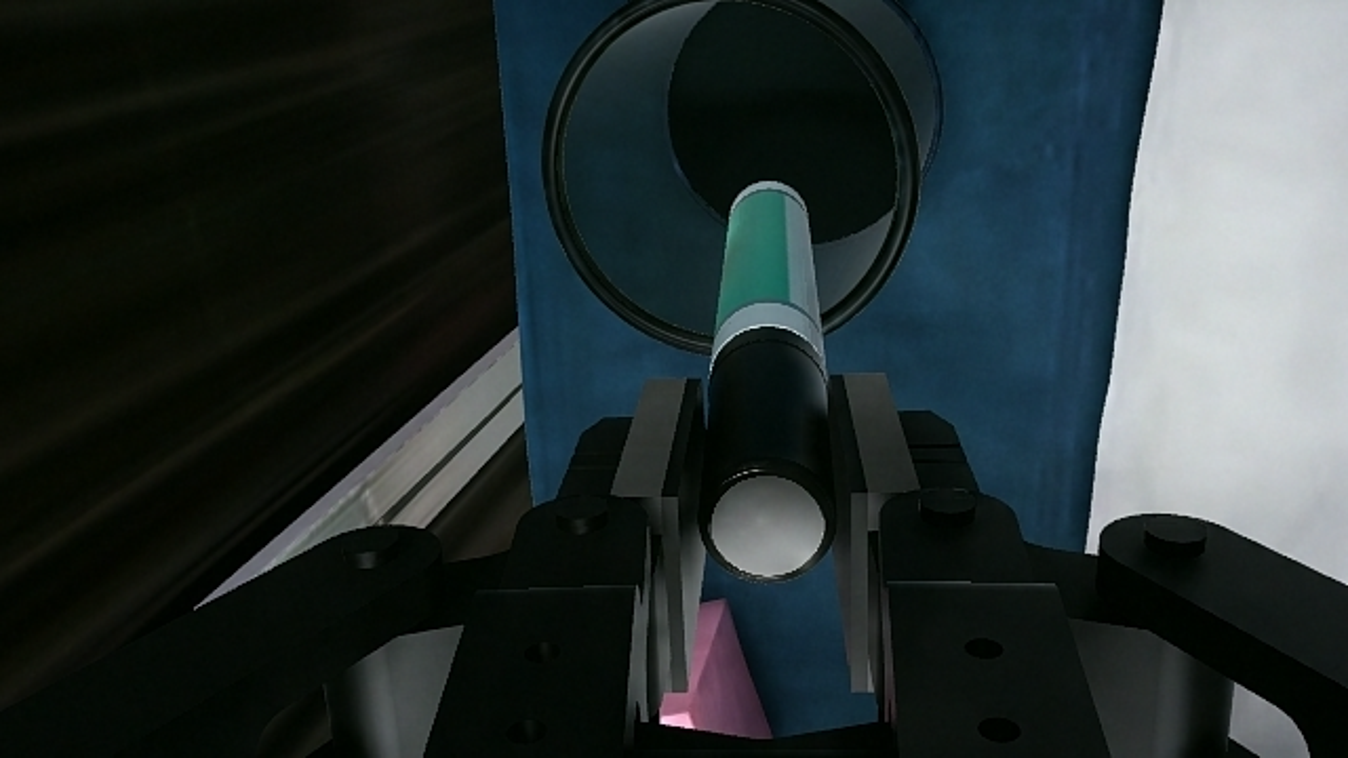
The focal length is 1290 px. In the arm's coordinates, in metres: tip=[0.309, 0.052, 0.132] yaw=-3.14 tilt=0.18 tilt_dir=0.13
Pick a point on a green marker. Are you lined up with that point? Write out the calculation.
Green marker: pixel (750, 274)
Going straight down, the gripper lands at: (820, 343)
Offset right in the picture ≈ -0.012 m
Offset up in the picture ≈ 0.009 m
Picture right, in the arm's axes = (cos(yaw), sin(yaw)) = (cos(-3.14), sin(-3.14)) = (-1.000, -0.002)
Picture up, in the arm's axes = (-sin(yaw), cos(yaw)) = (0.002, -1.000)
Move = offset right * picture right + offset up * picture up = -0.012 * (-1.000, -0.002) + 0.009 * (0.002, -1.000) = (0.012, -0.009) m
Goal = tip + move = (0.309, 0.052) + (0.012, -0.009) = (0.321, 0.043) m
Distance to move = sqrt(0.012^2 + (-0.009)^2) = 0.015 m
Lined up (within 0.02 m)? 0.015 < 0.02, so yes
